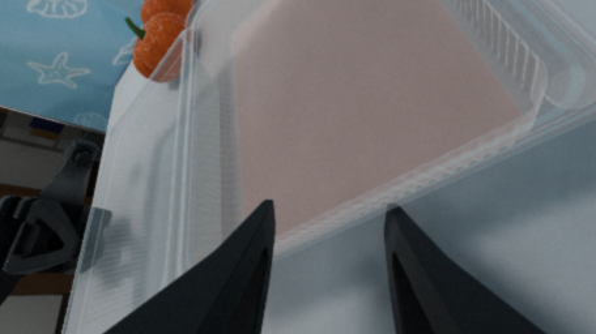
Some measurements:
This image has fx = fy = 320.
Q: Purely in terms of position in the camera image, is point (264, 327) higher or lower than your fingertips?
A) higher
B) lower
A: B
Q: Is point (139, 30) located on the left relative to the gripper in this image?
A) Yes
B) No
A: A
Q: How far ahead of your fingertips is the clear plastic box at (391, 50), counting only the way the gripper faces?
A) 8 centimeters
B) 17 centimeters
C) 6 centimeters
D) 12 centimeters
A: A
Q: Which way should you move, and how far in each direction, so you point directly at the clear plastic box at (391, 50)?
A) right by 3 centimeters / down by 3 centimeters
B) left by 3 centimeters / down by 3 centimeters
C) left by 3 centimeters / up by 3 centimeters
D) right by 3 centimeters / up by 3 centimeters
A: D
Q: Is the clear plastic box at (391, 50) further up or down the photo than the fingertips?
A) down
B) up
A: B
